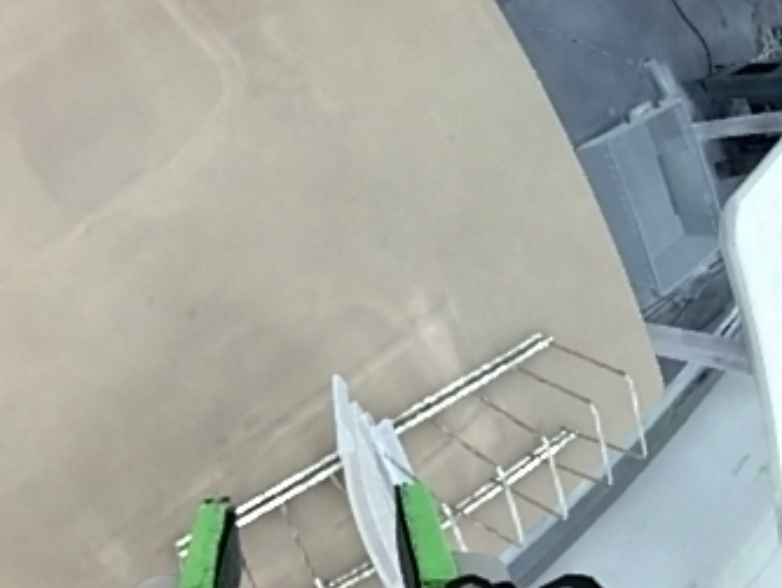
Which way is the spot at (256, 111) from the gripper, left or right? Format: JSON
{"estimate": "left"}
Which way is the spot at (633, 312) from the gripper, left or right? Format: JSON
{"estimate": "right"}
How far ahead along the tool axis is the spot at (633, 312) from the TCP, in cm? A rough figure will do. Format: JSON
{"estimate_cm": 29}
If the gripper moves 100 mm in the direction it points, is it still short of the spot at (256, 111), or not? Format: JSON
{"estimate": true}
